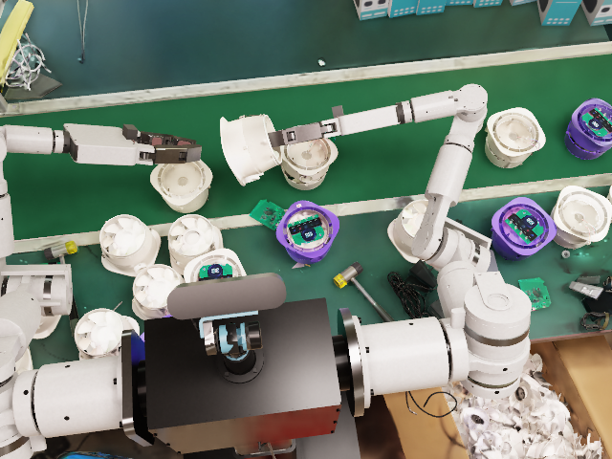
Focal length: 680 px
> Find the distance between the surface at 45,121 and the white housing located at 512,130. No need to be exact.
The segment joining the surface at 45,121 and the white housing located at 512,130 has a length of 1.3 meters.
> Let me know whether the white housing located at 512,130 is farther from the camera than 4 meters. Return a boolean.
False
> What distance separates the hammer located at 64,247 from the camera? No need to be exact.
By my estimate, the hammer located at 64,247 is 1.7 meters from the camera.
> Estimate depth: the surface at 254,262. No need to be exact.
In camera coordinates, the surface at 254,262 has a depth of 1.8 meters.
